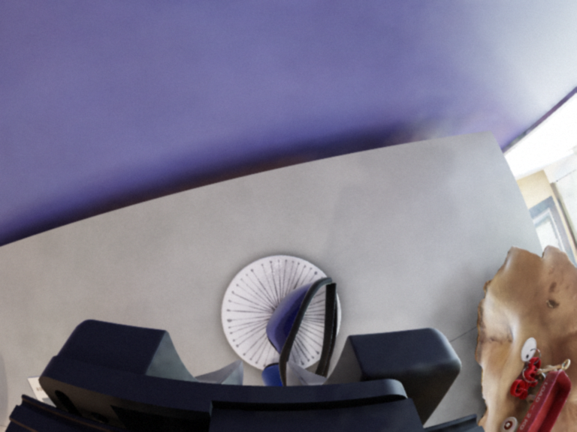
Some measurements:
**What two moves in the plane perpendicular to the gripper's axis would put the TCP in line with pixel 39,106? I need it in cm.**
Left: 15.4 cm, up: 14.7 cm.

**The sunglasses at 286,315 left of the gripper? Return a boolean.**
False

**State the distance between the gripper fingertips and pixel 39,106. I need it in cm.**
22.2 cm.

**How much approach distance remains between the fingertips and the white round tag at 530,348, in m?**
0.043 m.

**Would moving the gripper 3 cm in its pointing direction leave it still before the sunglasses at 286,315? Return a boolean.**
True

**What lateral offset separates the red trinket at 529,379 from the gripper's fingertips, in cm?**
Right: 29.7 cm.

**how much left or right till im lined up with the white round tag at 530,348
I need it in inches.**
Right: 11.6 in.

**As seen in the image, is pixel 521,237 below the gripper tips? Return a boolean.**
False.

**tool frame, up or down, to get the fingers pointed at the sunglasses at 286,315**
Down.

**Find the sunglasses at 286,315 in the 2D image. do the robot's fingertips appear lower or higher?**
Lower.

